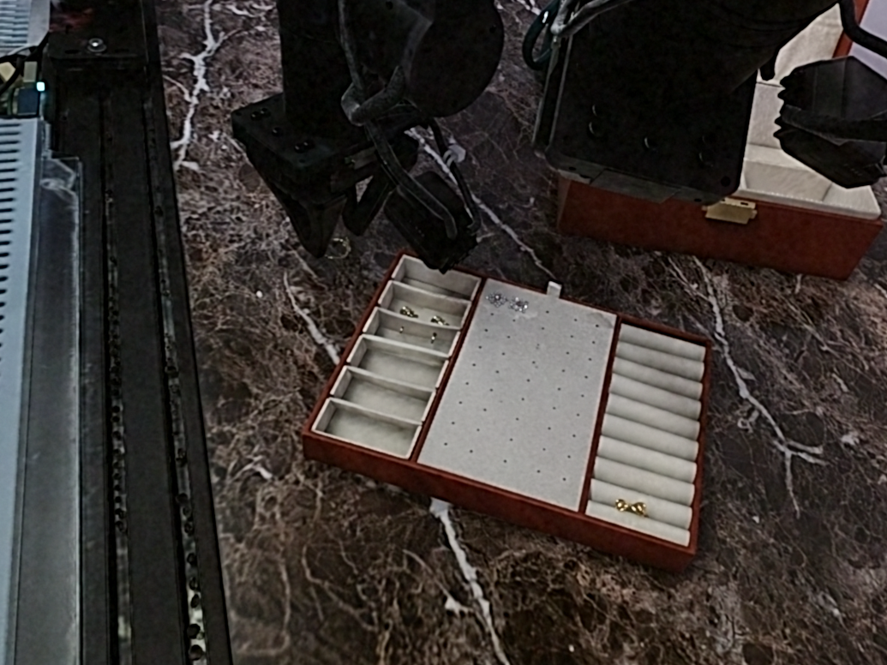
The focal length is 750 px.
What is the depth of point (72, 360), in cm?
42.2
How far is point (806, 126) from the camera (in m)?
0.18
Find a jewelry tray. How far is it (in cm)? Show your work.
Pixel: (559, 382)
Opposite edges: (348, 344), (703, 456)
Span in pixels = √((703 - 348)² + (456 - 344)²) = 372 px
Physical span ≈ 21.5 cm
Distance from the camera = focal length · physical span / span in pixels = 750 · 21.5 / 372 = 43.3 cm
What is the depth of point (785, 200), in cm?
53.5
